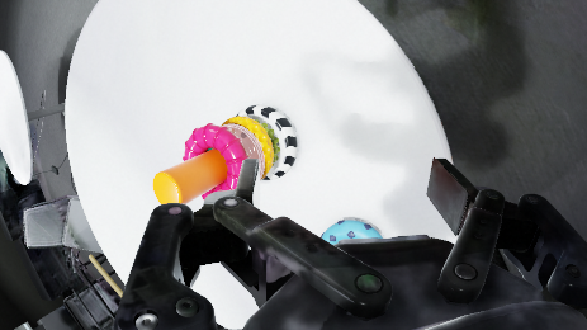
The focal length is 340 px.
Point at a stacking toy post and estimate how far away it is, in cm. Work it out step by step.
Location: (194, 180)
Edge pixels: (183, 162), (198, 196)
Apparent size = √((198 − 183)² + (196 − 162)²) = 37 px
Physical size ≈ 3.7 cm
Distance = focal length × physical size ÷ apparent size = 340 × 3.7 ÷ 37 = 34.0 cm
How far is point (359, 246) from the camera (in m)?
0.094
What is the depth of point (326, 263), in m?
0.078
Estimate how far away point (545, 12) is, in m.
0.968
